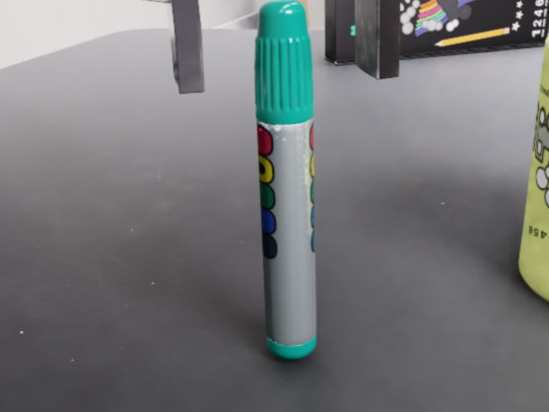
Please determine how far apart the spot at x=361, y=400 and the marker near x=294, y=273 are.
A: 87 mm
B: 45 mm
C: 23 mm
-> B
depth from camera for the spot at x=507, y=15
A: 742 mm
B: 382 mm
-> A
Say the depth of the spot at x=349, y=74.
A: 674 mm
B: 1011 mm
C: 1515 mm
-> A
So how far away from us is the marker near x=294, y=273 in this picture?
A: 227 mm
B: 110 mm
-> A
Identify whichever of the spot at x=251, y=125 and the spot at x=160, y=233 lies farther from the camera.
A: the spot at x=251, y=125
B: the spot at x=160, y=233
-> A
What's the length of the vector from the spot at x=161, y=277 to the spot at x=349, y=74?
A: 279 mm
B: 939 mm
C: 418 mm
D: 627 mm
-> C
In this picture, how far from the camera is the spot at x=161, y=277?
A: 63 mm
B: 304 mm
C: 139 mm
-> B
